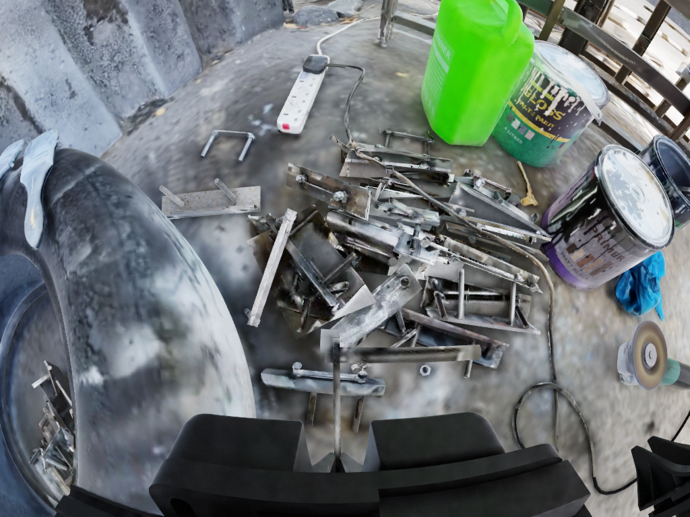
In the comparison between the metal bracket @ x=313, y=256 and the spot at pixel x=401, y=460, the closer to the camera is the spot at pixel x=401, y=460.
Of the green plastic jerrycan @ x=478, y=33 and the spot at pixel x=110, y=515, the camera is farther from the green plastic jerrycan @ x=478, y=33.
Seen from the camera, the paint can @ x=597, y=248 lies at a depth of 0.35 metres.
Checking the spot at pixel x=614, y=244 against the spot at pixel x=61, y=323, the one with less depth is the spot at pixel x=61, y=323.
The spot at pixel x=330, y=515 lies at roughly 0.03 metres from the camera.
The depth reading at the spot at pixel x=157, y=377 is 0.19 metres.
